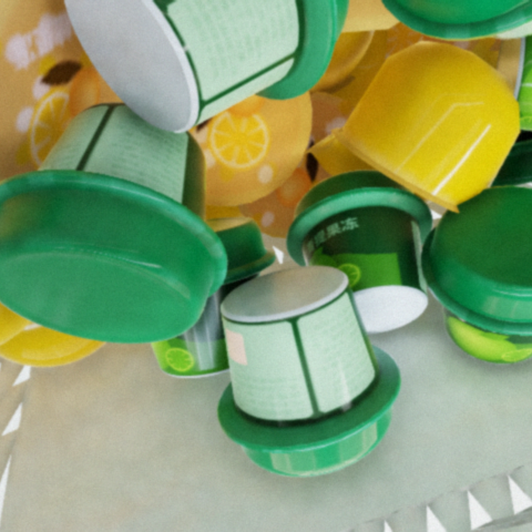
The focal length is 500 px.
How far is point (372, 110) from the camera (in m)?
0.175
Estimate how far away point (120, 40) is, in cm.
10.8
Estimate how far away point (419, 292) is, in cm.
17.7
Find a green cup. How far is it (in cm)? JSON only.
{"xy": [319, 416], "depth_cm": 14.0}
